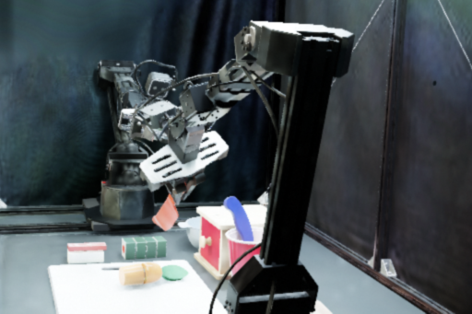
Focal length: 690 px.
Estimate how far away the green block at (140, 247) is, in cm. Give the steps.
Actual size ≈ 4.7 cm
Endpoints: (139, 236), (141, 258)
Size in the image = √((141 − 139)² + (258 − 236)²) = 22 px
Depth = focal length × actual size ÷ size in the image = 690 × 4.7 ÷ 22 = 147.4 cm
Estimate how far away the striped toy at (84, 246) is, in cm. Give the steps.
Actual size ≈ 7.7 cm
Endpoints: (67, 247), (105, 246)
Size in the image = √((105 − 67)² + (247 − 246)²) = 38 px
Depth = focal length × actual size ÷ size in the image = 690 × 7.7 ÷ 38 = 139.8 cm
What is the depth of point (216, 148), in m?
1.130
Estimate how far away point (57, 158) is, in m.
1.788
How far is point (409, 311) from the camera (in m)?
1.214
